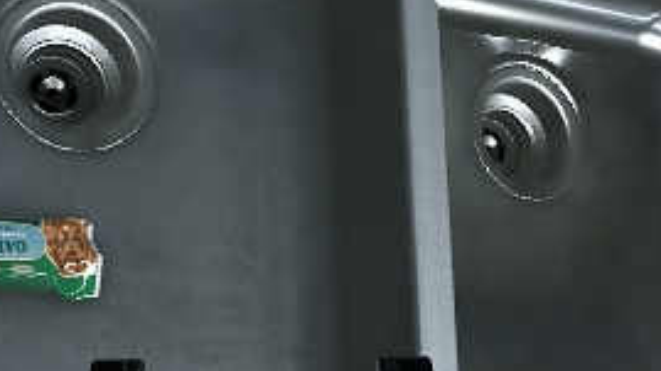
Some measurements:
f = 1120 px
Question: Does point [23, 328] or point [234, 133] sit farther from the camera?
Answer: point [234, 133]

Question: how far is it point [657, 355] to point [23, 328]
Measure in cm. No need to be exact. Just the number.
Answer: 52

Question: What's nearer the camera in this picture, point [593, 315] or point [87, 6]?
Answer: point [87, 6]

